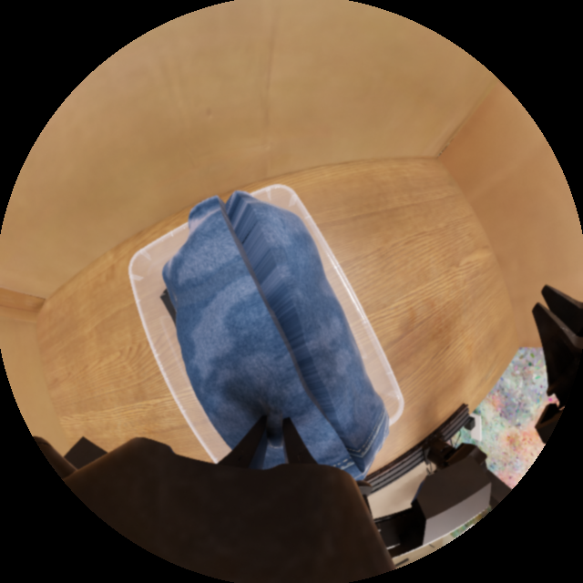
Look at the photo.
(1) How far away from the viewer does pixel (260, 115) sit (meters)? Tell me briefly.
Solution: 0.253 metres or so.
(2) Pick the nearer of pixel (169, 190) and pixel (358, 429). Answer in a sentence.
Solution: Pixel (358, 429) is nearer the lens.
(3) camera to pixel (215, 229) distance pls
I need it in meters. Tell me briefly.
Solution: 0.155 metres, roughly.
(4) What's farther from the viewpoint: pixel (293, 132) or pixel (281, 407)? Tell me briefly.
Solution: pixel (293, 132)
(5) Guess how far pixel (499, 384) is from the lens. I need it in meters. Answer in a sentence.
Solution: I'd say 0.516 metres.
